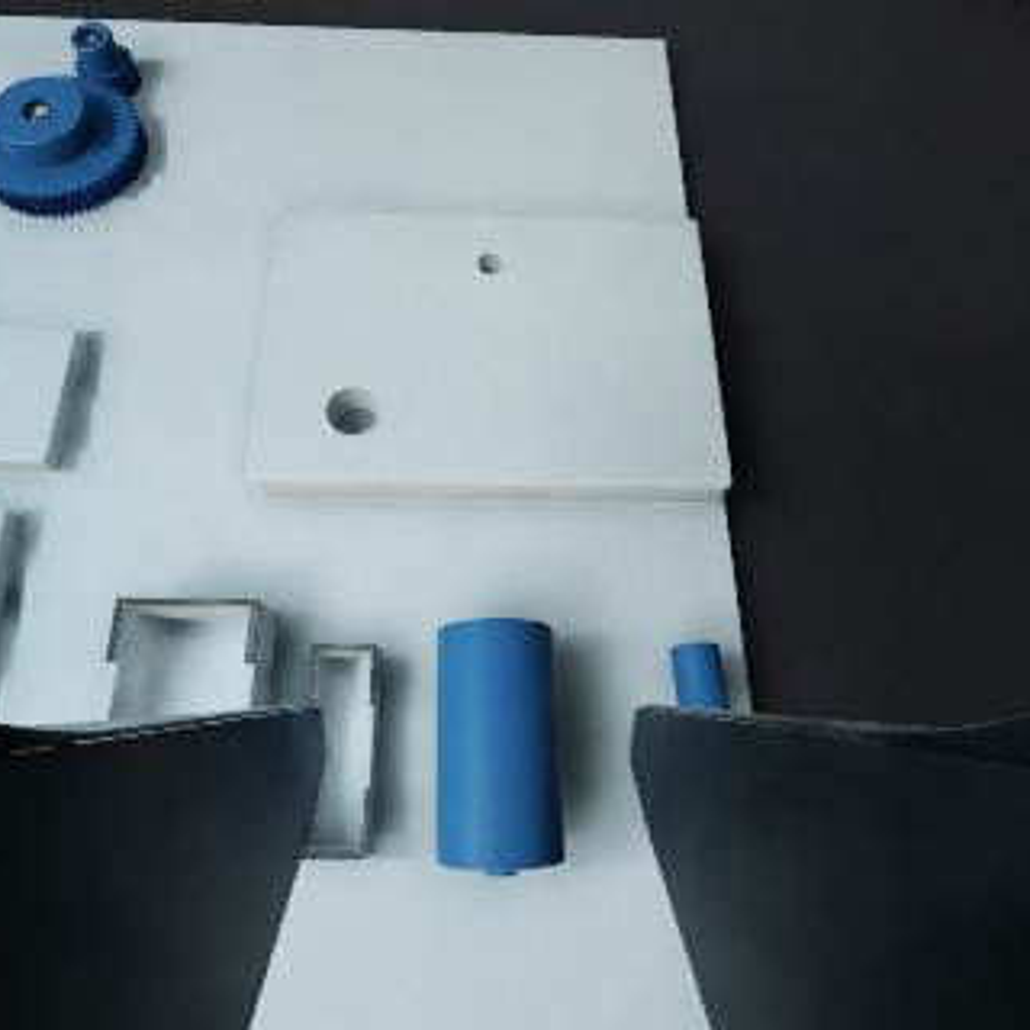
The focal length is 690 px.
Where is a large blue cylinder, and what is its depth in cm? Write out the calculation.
Location: (510, 796)
Edge pixels: (500, 618), (500, 874)
Apparent span = 874 - 618 = 256 px
Real span ≈ 5.9 cm
Depth = focal length × real span / apparent span = 690 × 5.9 / 256 = 15.9 cm
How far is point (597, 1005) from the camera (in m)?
0.176
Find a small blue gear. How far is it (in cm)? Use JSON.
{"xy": [94, 62], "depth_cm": 26.3}
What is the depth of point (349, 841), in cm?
18.7
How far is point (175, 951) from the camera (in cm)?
6.0
